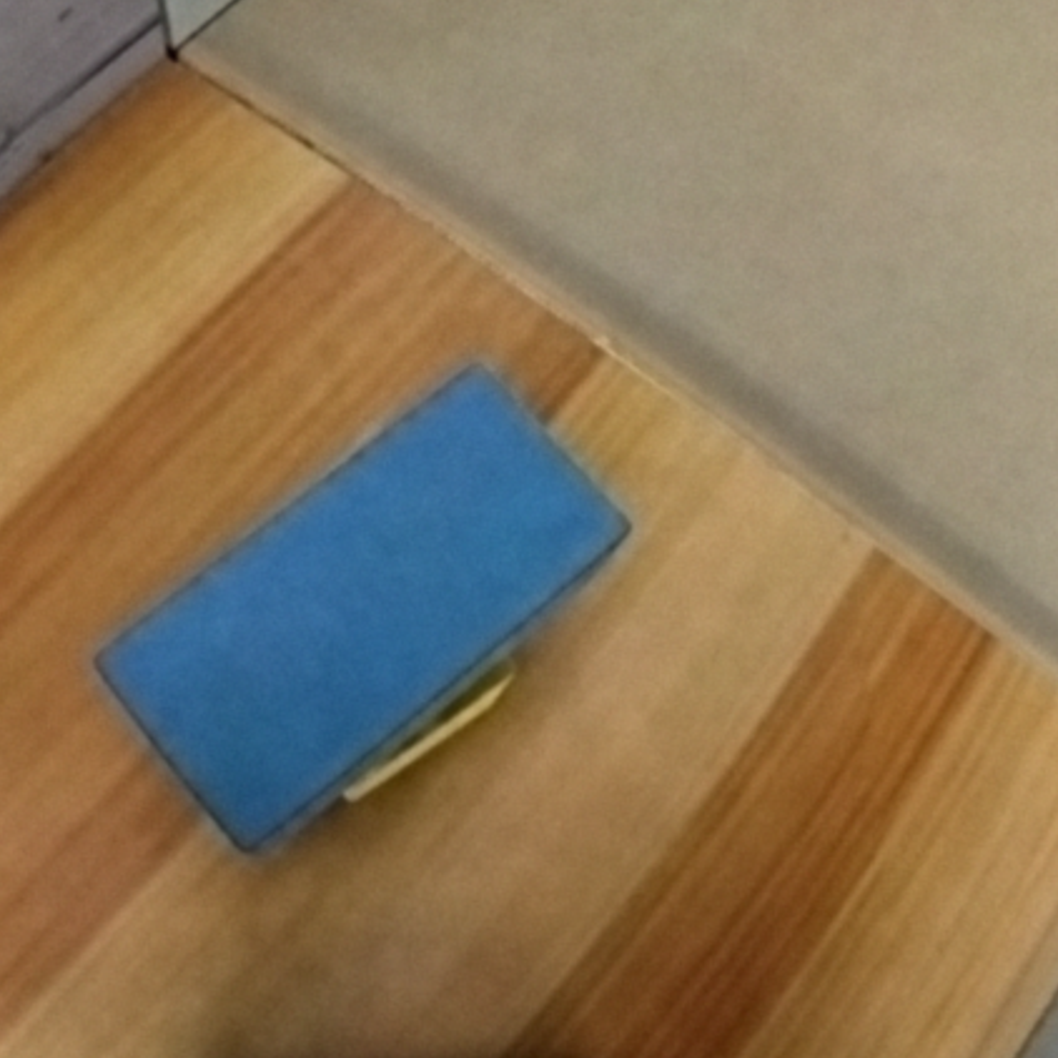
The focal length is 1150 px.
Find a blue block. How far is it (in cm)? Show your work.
Location: (442, 520)
Edges: (169, 764), (563, 448)
Size in pixels = √((563 − 169)² + (764 − 448)²) = 505 px
True size ≈ 5.7 cm
Distance = focal length × true size ÷ size in pixels = 1150 × 5.7 ÷ 505 = 13.0 cm
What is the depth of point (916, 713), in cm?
17.5
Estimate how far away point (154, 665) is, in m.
0.123
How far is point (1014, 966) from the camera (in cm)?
15.7
